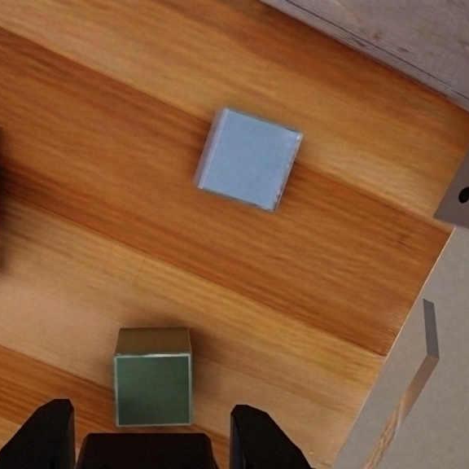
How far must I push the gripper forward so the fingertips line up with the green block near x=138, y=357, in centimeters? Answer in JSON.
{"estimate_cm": 1.8}

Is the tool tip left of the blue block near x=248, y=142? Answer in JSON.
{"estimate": true}

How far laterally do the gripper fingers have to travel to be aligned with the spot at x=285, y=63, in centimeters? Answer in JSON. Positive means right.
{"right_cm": 5.1}

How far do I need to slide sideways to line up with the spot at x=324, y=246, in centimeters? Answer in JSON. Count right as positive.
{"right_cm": 7.0}

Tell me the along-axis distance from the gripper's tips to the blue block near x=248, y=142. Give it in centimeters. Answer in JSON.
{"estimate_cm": 2.0}

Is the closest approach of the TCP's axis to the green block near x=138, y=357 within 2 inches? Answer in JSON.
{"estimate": true}

